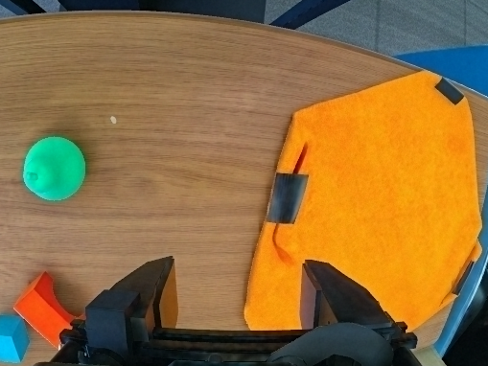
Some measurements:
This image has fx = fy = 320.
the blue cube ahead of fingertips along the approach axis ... 0.053 meters
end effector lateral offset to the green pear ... left 0.105 meters
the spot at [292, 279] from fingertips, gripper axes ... right 0.040 meters, down 0.055 meters, forward 0.141 meters
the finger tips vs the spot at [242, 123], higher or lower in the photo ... lower
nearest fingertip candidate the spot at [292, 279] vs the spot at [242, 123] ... the spot at [242, 123]
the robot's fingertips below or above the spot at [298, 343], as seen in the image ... above
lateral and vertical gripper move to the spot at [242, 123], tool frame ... left 0.002 meters, up 0.073 meters
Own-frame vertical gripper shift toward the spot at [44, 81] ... up
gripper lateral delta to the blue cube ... left 0.194 meters
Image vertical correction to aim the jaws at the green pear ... up
